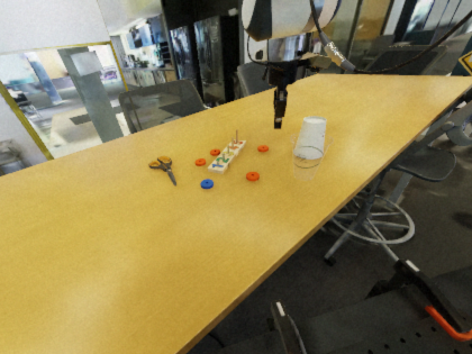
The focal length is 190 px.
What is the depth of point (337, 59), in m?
0.293
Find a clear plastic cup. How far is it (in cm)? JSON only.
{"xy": [316, 150], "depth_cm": 42.6}
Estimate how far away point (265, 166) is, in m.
0.577
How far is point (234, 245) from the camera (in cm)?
36.8
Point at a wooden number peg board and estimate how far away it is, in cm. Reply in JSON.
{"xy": [233, 147], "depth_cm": 67.5}
